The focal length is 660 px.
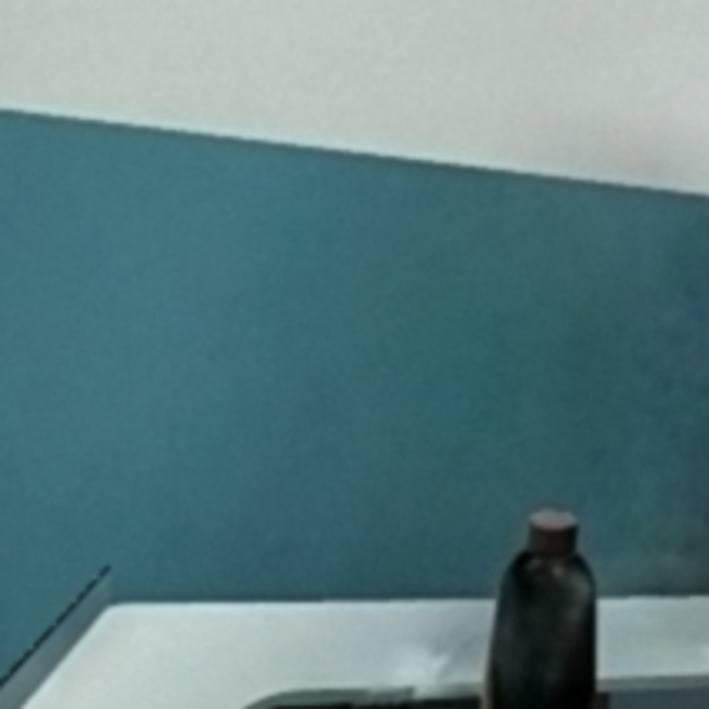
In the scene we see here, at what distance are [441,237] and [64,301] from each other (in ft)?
0.39

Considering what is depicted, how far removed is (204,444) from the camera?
0.786 ft

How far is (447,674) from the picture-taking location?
0.16m

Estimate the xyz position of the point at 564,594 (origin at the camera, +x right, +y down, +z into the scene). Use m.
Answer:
(0.035, 0.040, 0.100)

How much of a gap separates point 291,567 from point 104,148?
0.483 ft

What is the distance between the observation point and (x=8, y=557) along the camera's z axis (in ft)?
0.81

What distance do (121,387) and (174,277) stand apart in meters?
0.04

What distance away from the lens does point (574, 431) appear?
23.0cm

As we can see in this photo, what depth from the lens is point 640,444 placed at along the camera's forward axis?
0.752 feet

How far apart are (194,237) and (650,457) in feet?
0.58

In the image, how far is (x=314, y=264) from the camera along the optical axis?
231 millimetres

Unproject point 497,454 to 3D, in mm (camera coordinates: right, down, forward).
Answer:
(55, 38, 233)

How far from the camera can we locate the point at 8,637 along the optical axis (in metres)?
0.25

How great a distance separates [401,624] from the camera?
0.19 metres

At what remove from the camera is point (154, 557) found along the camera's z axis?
0.803 feet

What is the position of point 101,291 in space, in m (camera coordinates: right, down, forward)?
(-0.073, -0.017, 0.237)
